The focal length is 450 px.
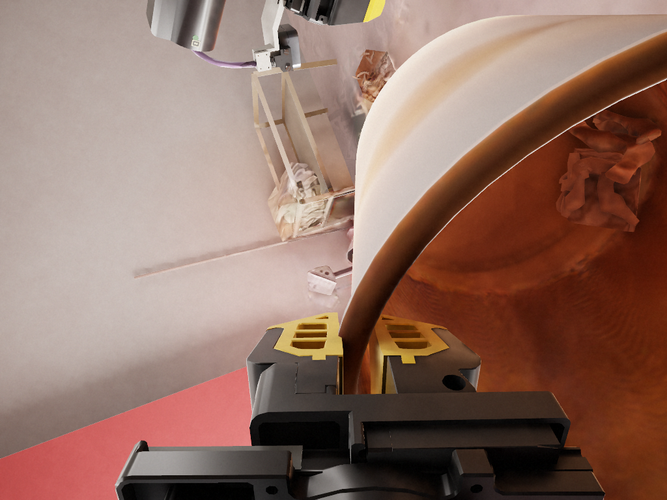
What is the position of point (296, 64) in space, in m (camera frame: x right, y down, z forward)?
(-0.043, -0.216, 0.525)

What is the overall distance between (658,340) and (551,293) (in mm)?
81

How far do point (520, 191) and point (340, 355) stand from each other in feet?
0.95

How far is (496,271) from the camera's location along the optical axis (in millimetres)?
395

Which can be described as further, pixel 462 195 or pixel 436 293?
pixel 436 293

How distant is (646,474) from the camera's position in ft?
0.81

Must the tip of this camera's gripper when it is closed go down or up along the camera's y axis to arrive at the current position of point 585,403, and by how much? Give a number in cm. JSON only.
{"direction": "down", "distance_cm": 6.4}

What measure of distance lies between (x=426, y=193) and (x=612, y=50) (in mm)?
68

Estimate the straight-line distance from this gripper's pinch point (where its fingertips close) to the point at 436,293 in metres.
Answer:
0.19

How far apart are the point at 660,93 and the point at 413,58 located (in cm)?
15.3

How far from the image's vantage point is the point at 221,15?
478 millimetres

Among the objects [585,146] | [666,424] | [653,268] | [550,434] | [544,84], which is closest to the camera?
[550,434]

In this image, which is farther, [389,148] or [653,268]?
[653,268]

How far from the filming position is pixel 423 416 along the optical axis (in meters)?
0.10

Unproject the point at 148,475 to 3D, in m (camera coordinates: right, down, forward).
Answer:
(-0.036, 0.044, 0.088)

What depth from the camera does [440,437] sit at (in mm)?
95

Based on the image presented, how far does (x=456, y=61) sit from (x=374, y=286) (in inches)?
5.56

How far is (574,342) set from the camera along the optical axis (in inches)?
12.58

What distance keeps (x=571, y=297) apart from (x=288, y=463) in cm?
31.8

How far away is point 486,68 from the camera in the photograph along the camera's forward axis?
0.18m

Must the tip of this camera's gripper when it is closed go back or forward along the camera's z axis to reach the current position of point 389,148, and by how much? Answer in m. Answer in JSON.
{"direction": "forward", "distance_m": 0.021}

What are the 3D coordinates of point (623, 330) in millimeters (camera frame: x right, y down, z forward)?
(196, 54, 306)

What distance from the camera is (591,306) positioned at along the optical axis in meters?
0.33

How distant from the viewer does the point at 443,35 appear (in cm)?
29.5

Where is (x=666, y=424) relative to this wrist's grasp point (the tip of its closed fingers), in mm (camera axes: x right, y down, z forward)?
(182, 67, 69)

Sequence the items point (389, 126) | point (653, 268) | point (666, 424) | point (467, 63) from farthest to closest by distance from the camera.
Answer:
point (653, 268) → point (666, 424) → point (389, 126) → point (467, 63)

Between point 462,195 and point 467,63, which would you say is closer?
point 462,195
